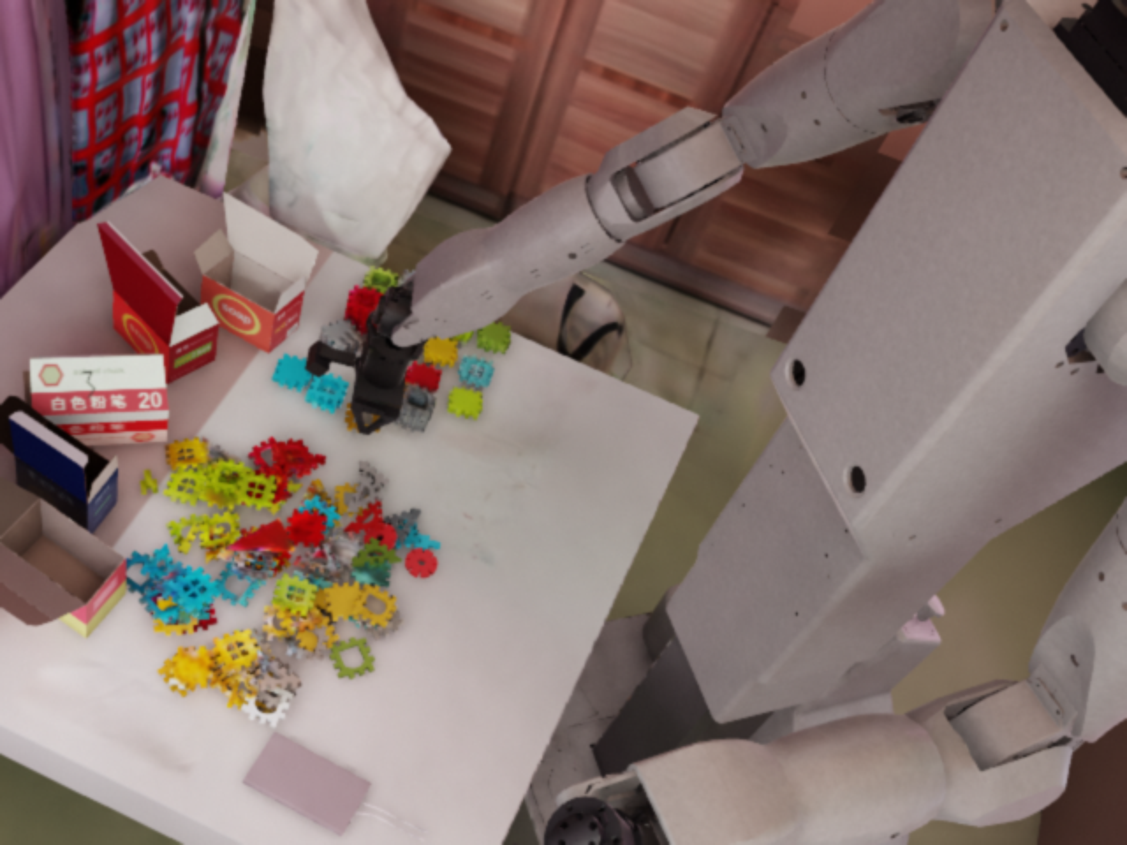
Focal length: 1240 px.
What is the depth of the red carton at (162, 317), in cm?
167.3
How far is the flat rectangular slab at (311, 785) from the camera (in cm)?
145.0
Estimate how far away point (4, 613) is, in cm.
148.3
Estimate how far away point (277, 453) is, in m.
1.689
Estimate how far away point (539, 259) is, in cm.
149.2
